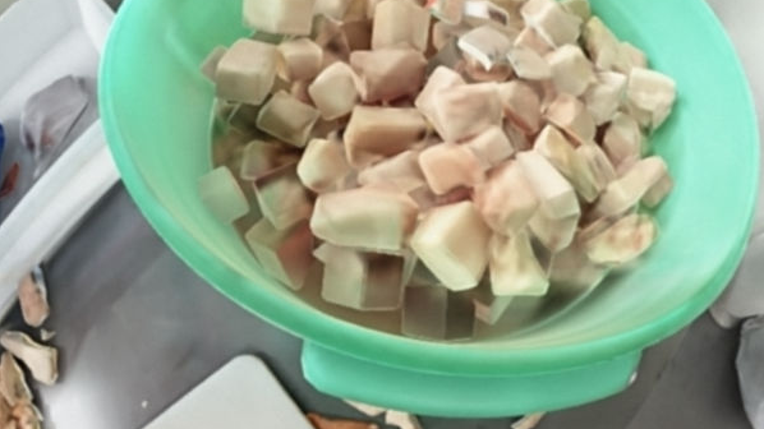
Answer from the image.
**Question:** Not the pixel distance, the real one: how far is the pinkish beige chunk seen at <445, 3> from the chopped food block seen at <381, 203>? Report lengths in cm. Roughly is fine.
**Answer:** 11 cm.

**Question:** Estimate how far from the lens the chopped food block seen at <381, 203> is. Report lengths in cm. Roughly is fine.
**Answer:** 12 cm.

